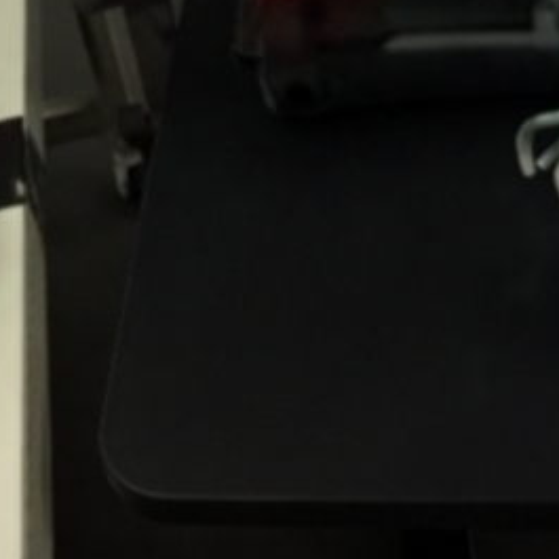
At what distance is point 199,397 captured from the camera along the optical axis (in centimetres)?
22.7

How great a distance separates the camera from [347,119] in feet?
0.950

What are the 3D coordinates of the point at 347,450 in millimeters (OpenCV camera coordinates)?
(15, 39, 214)

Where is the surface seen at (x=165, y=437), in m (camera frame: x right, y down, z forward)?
(-0.029, 0.039, 0.221)

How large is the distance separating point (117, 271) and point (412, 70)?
109.7cm

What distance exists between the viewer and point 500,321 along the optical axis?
0.763 feet

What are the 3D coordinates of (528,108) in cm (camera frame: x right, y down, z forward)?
(7.7, -5.4, 28.2)

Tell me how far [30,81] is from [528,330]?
8.55 inches

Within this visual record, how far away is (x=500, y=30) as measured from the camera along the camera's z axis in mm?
266

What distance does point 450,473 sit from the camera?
20.8cm

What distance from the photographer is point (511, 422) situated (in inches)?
8.44

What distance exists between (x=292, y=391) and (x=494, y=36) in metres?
0.124

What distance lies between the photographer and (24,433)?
22.7 cm

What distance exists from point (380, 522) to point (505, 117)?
0.135m

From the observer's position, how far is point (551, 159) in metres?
0.214

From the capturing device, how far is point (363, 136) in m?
0.283
